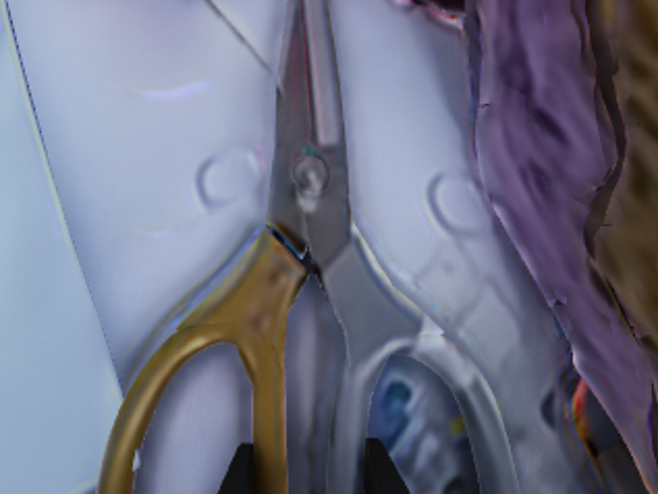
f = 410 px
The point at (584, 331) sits 114 millimetres from the camera.
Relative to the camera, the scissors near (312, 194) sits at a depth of 116 millimetres.
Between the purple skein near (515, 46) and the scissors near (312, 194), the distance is 75 millimetres.
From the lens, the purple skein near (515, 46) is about 119 millimetres away.
